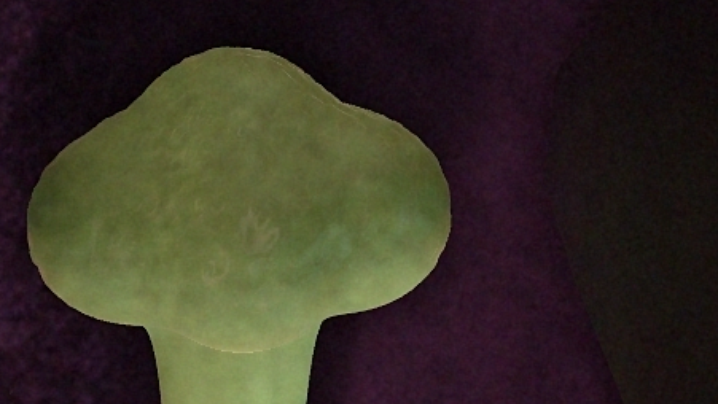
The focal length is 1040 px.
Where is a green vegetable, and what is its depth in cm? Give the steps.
Location: (250, 159)
Edge pixels: (74, 141), (325, 319)
Apparent size = √((325 − 74)² + (319 − 141)²) = 308 px
Actual size ≈ 2.3 cm
Depth = focal length × actual size / apparent size = 1040 × 2.3 / 308 = 7.8 cm
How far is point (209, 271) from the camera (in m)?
0.073
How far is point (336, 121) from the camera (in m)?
0.082
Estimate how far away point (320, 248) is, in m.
0.075
